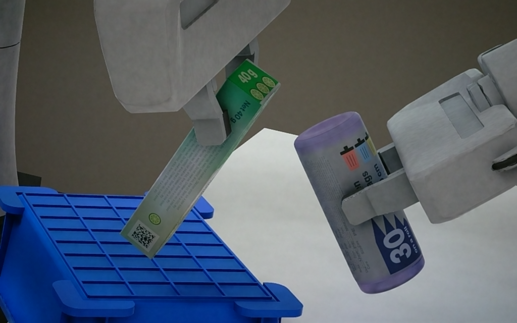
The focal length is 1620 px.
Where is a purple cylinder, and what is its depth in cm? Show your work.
Pixel: (345, 153)
Edge pixels: (322, 121), (398, 286)
Apparent size = √((398 - 322)² + (286 - 121)²) = 182 px
True size ≈ 11.8 cm
Depth = focal length × true size / apparent size = 1620 × 11.8 / 182 = 105.0 cm
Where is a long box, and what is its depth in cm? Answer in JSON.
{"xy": [198, 168], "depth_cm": 100.0}
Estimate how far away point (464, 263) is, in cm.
144.7
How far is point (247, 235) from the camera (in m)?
1.428
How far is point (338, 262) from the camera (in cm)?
139.8
